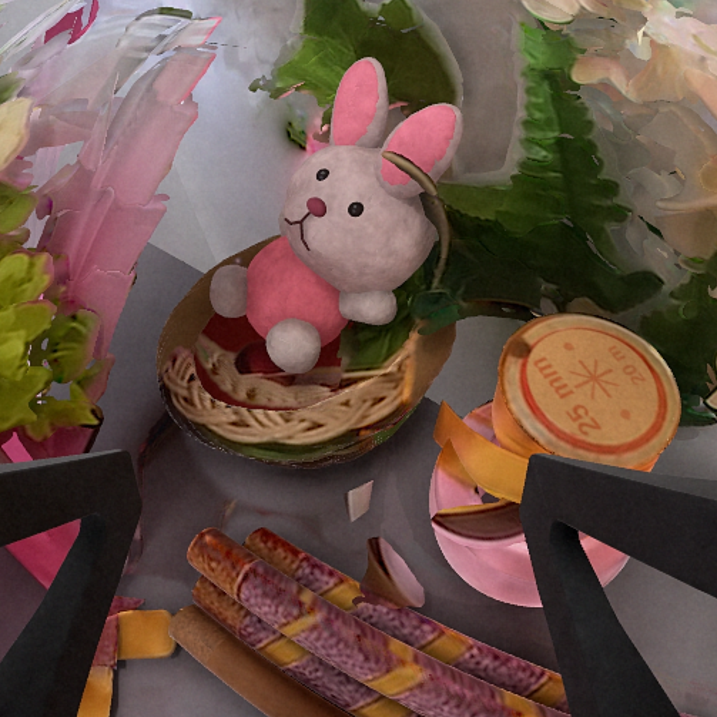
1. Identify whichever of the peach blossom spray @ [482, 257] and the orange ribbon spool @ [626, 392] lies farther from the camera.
the peach blossom spray
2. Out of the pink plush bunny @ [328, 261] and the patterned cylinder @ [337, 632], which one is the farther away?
the pink plush bunny
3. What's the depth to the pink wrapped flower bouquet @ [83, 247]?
12.7 cm
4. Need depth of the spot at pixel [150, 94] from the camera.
12.1 cm
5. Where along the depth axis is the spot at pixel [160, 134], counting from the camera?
11.5 cm
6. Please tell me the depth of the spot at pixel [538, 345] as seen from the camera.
14.0 cm
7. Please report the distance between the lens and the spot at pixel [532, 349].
13.9 cm
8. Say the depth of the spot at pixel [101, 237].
12.6 cm
